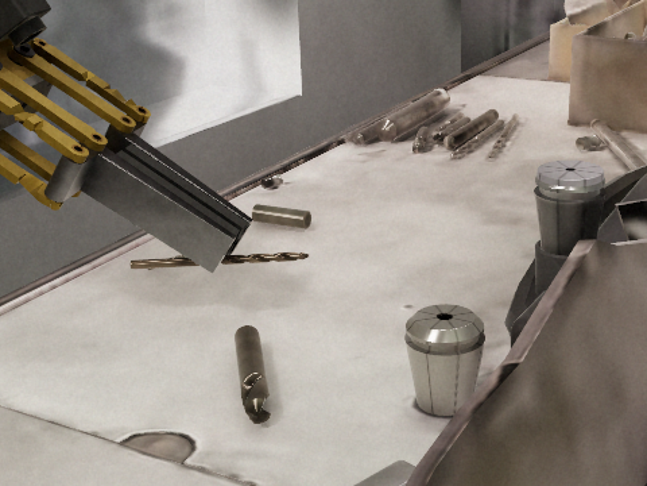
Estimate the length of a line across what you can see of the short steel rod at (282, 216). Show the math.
Actual size ≈ 3.6 cm
Edge pixels: (252, 212), (311, 220)
Size in the image = sqrt((311 - 252)^2 + (220 - 212)^2) = 60 px
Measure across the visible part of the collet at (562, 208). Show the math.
Actual size ≈ 2.8 cm
Edge pixels: (536, 208), (602, 208)
Size in the image = 602 - 536 = 66 px
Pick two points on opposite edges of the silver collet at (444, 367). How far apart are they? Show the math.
Actual size ≈ 4.4 cm
Edge pixels: (444, 304), (444, 415)
Size in the image = 415 - 304 = 111 px
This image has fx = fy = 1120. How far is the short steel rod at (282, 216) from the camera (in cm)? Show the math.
Distance = focal length * actual size / size in the image = 1120 * 3.6 / 60 = 67.2 cm
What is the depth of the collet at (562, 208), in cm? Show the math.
Distance = focal length * actual size / size in the image = 1120 * 2.8 / 66 = 47.5 cm
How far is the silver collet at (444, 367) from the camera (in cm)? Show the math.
Distance = focal length * actual size / size in the image = 1120 * 4.4 / 111 = 44.4 cm
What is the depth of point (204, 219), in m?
0.51
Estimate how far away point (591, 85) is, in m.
0.82
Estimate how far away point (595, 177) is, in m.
0.46
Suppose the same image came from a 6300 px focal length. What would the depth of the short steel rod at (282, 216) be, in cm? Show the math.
Distance = focal length * actual size / size in the image = 6300 * 3.6 / 60 = 378.0 cm
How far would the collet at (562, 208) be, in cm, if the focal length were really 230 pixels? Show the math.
Distance = focal length * actual size / size in the image = 230 * 2.8 / 66 = 9.8 cm
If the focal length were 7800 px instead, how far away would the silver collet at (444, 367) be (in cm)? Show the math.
Distance = focal length * actual size / size in the image = 7800 * 4.4 / 111 = 309.2 cm
